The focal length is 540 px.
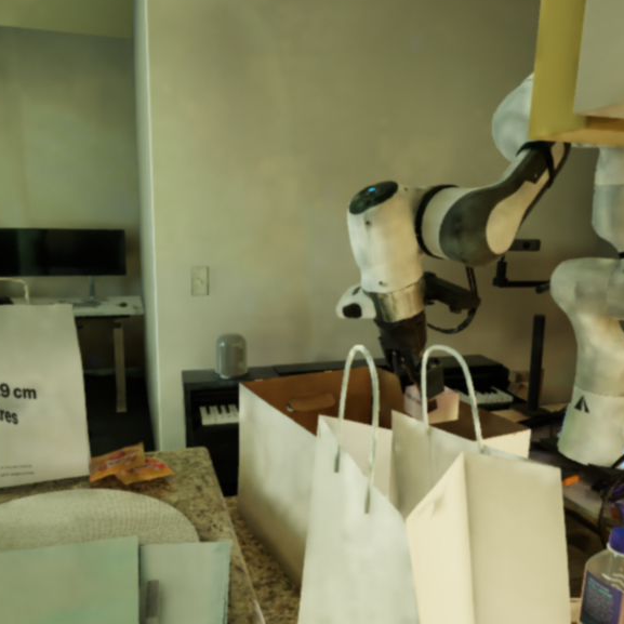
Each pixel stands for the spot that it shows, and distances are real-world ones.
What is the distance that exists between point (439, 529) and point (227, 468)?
79.64 inches

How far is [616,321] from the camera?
1079 millimetres

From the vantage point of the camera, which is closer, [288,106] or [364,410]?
[364,410]

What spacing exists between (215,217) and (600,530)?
1714mm

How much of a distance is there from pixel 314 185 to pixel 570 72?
2230 mm

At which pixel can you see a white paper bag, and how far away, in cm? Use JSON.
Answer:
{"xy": [11, 375], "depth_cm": 84.1}

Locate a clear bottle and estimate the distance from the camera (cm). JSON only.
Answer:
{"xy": [613, 609], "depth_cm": 66.8}

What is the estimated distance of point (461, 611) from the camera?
1.172 ft

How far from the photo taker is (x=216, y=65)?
82.50 inches

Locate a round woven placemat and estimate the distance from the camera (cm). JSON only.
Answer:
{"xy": [75, 526], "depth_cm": 74.4}

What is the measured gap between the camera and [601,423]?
1.04 meters

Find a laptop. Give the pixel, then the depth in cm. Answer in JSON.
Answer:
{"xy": [5, 591], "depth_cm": 58.8}

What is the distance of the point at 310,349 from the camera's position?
2428 mm

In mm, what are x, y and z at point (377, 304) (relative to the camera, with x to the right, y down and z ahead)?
(91, -10, 759)

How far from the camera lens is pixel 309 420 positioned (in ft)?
3.54

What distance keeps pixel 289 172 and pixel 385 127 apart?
0.48m

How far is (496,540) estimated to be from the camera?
375 mm

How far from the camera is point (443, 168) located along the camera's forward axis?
2496 mm

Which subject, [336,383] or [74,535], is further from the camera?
[336,383]

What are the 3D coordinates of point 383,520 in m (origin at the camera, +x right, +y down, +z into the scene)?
(0.044, 0.129, 0.331)

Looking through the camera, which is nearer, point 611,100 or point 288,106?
point 611,100
